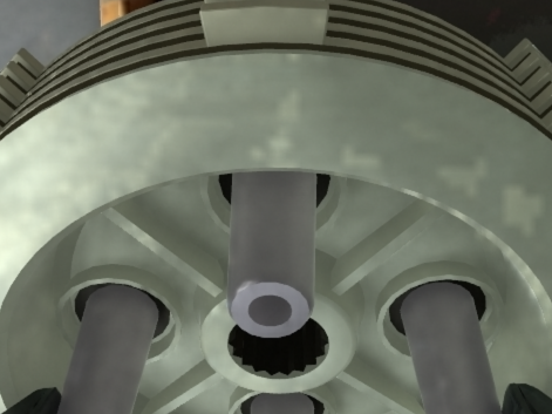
A string stretched from the point at (154, 163) to the point at (468, 237) would measure 5.5 cm.
A string stretched from the point at (518, 263) to the point at (97, 374) would measure 6.2 cm.
A string stretched from the point at (230, 119) to the point at (485, 323) would measure 6.7 cm.
The distance between the lens and the point at (154, 163) is 7.6 cm.
The picture puts the point at (408, 285) at a depth of 10.8 cm.
